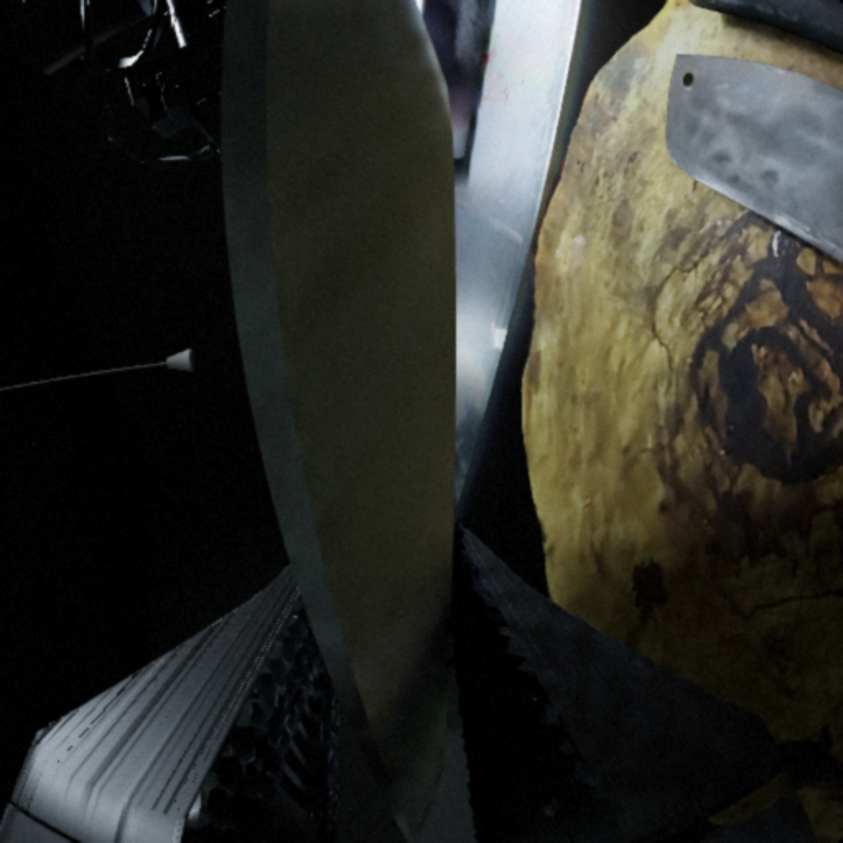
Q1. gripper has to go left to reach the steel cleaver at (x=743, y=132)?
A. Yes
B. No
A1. B

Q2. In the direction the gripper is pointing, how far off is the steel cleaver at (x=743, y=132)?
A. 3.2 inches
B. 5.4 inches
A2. B

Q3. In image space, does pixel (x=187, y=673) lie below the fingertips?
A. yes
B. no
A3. A

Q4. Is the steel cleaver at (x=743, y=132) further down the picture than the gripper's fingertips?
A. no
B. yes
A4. A

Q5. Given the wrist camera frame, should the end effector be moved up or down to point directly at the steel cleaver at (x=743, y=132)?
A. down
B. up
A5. B

